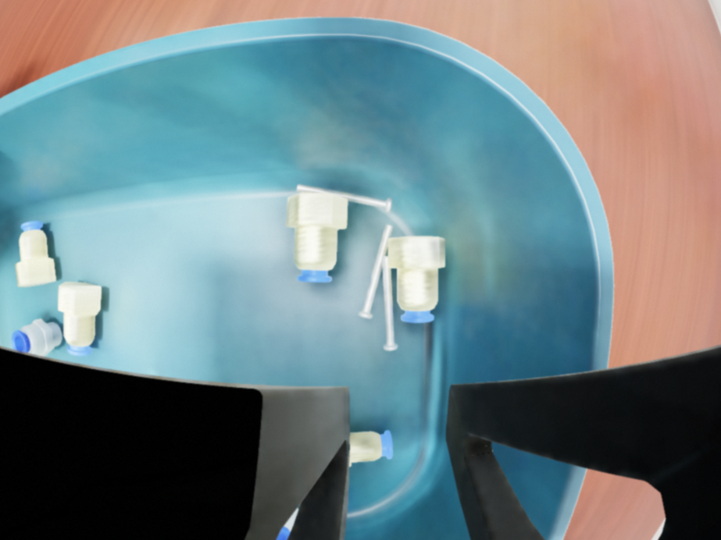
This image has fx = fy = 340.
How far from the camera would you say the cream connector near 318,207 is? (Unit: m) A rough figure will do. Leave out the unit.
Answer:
0.10
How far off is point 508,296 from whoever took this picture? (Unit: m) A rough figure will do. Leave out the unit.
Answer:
0.08
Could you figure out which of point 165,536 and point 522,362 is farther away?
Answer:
point 522,362
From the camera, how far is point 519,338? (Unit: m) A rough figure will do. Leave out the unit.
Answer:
0.08
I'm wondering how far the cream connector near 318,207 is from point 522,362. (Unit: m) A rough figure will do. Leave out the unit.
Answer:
0.07
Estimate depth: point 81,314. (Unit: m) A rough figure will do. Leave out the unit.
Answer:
0.09
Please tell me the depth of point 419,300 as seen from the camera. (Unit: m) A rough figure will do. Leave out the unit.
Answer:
0.10
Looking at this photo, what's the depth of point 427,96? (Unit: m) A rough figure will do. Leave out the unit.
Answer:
0.06
